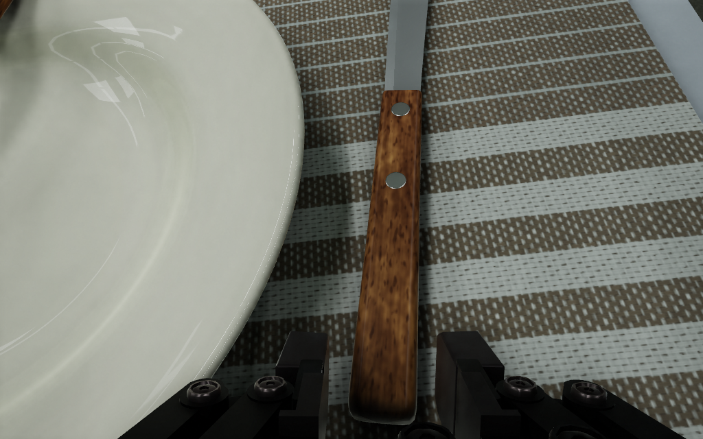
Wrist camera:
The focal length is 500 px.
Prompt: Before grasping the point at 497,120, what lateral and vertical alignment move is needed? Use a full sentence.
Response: Lining up the fingers on the point at 497,120 means moving them 4.0 cm to the right and 5.5 cm up.

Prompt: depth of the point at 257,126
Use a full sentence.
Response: The point at 257,126 is at a depth of 13.2 cm.

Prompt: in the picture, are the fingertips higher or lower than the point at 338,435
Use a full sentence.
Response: The fingertips are higher in the picture.

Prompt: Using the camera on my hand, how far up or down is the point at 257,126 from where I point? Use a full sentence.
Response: In the eye-in-hand camera, the up/down gap between the gripper's aim and the point at 257,126 is 5.2 cm up.

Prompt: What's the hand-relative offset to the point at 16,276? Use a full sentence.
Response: The gripper-frame move from the fingertips to the point at 16,276 is 10.3 cm to the left, 1.0 cm up and 3.8 cm forward.

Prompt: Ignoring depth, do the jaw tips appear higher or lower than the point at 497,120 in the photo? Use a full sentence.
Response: The jaw tips are lower in the photo.

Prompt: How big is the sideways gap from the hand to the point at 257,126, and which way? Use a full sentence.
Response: To line the gripper up with the point at 257,126, it needs to move 3.1 cm to the left.

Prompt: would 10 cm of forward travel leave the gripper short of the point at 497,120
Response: No

